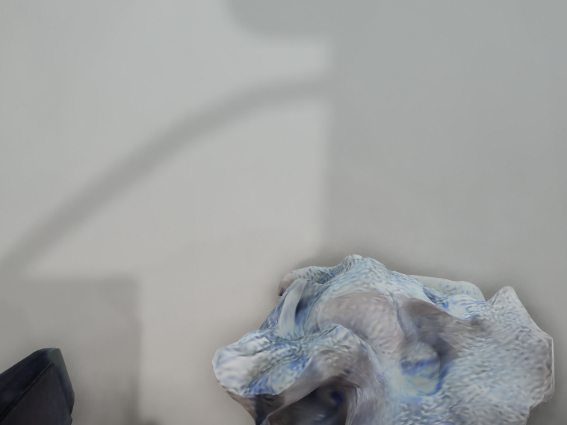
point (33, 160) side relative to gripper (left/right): Left.
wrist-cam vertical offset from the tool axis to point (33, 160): 0.022 meters up.
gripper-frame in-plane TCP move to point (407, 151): 0.007 meters right, then 0.024 meters up.
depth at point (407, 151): 0.098 meters.
